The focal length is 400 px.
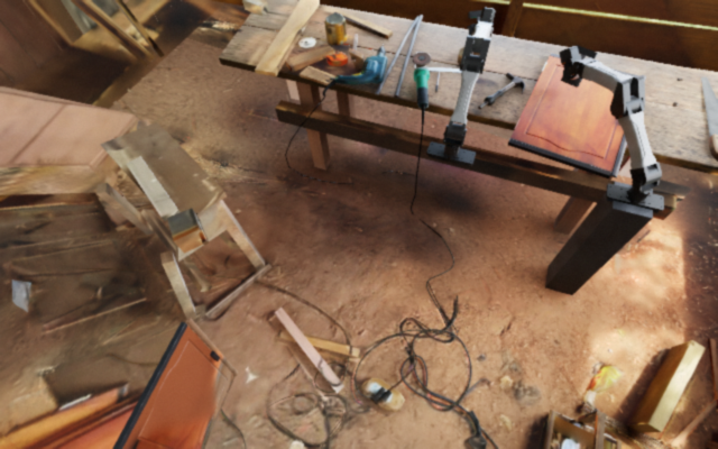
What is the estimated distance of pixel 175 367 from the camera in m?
1.432

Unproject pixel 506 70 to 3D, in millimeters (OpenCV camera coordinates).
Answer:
(735, -769, 1997)

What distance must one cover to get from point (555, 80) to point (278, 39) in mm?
1445

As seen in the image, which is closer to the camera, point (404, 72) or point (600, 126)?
point (600, 126)

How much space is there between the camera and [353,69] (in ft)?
6.778

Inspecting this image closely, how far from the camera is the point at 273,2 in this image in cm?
243.9

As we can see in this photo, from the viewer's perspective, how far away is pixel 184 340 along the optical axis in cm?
145.6

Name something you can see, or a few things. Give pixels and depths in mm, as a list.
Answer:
- blue electric drill (379, 62): 1997 mm
- wooden block (672, 387): 1734 mm
- long wooden slat (303, 18): 2293 mm

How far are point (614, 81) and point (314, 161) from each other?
174.1cm

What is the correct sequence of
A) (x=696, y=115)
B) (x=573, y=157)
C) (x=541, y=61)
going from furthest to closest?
1. (x=541, y=61)
2. (x=696, y=115)
3. (x=573, y=157)

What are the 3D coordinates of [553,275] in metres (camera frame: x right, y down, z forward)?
(1.014, 0.266, 2.087)

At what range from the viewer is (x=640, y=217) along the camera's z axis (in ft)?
5.013

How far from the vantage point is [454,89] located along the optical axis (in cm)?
194.5

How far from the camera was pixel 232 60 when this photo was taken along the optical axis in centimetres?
215.9

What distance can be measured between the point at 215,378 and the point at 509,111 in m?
1.794

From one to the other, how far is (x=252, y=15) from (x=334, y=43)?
60.0 centimetres

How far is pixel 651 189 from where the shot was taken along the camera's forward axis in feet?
4.887
